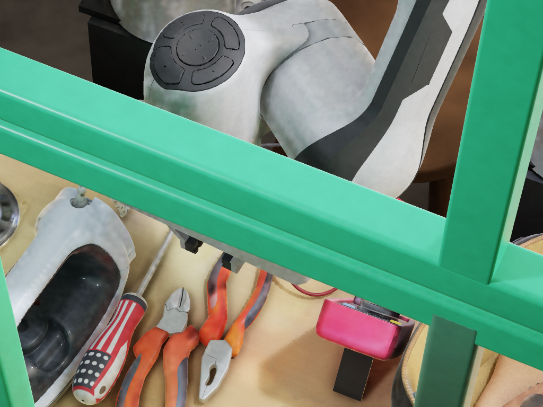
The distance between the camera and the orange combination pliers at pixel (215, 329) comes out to 142 cm.
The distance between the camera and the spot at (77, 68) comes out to 263 cm.
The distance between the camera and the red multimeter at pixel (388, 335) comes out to 131 cm.
